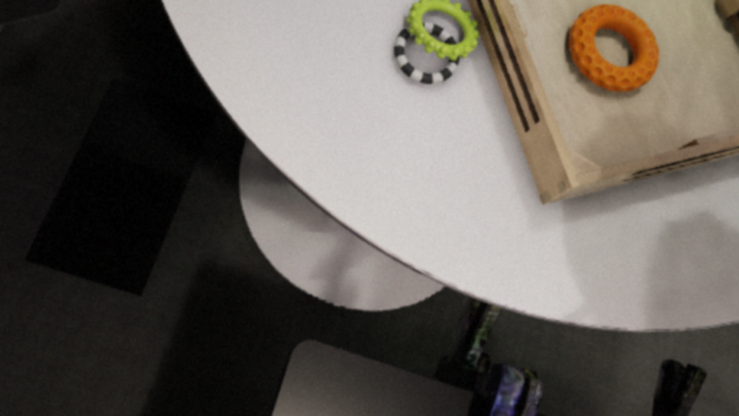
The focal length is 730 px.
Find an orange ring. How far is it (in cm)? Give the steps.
Position in the image: (626, 76)
Edge pixels: (569, 47), (657, 47)
Size in the image = 657 - 569 = 88 px
Real size ≈ 8.6 cm
Distance = focal length * real size / size in the image = 730 * 8.6 / 88 = 71.3 cm
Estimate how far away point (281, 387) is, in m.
0.619
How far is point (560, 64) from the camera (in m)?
0.677
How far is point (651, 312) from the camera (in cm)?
61.3
